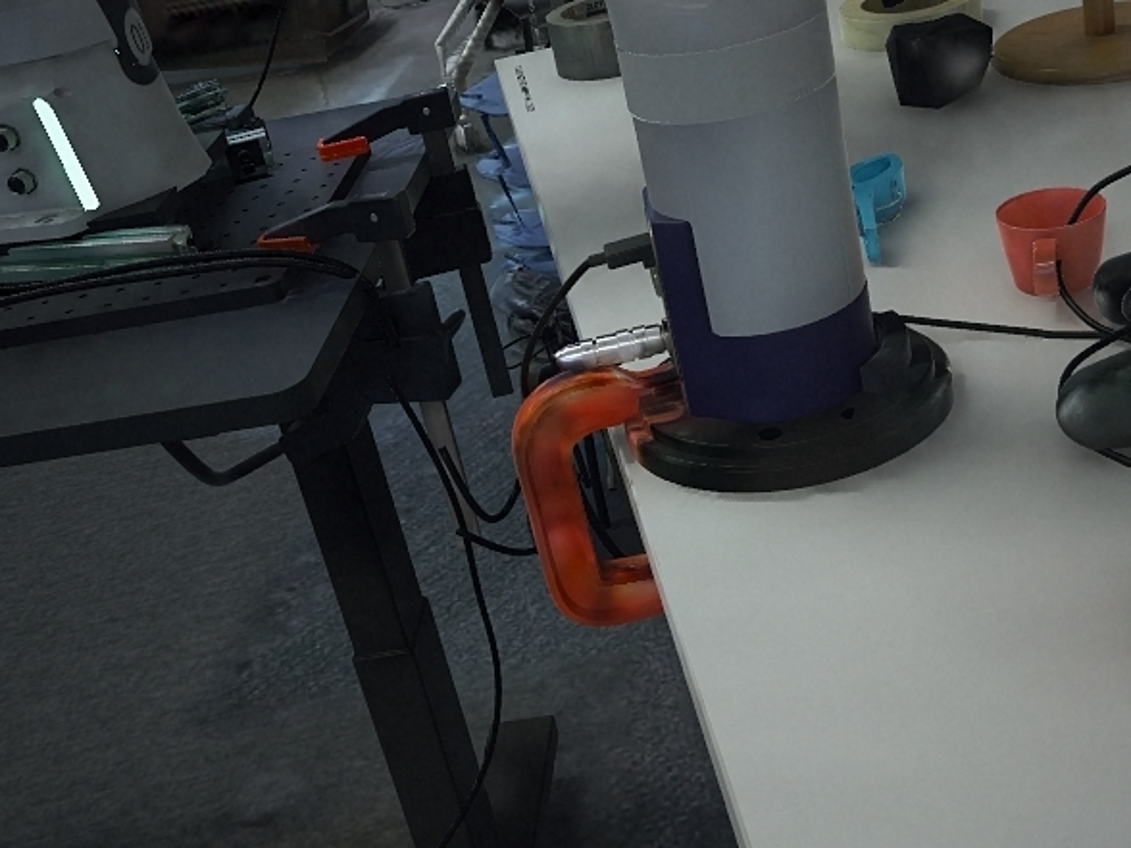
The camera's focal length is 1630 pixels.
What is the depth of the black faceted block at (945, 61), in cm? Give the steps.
Physical size ≈ 7.3 cm
Opposite edges: (890, 72), (992, 52)
Size in the image = √((992 - 890)² + (72 - 52)²) = 104 px
Depth = focal length × physical size / size in the image = 1630 × 7.3 / 104 = 114.4 cm
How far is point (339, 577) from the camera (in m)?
1.237
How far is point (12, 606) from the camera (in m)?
2.289
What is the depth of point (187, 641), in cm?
212.4
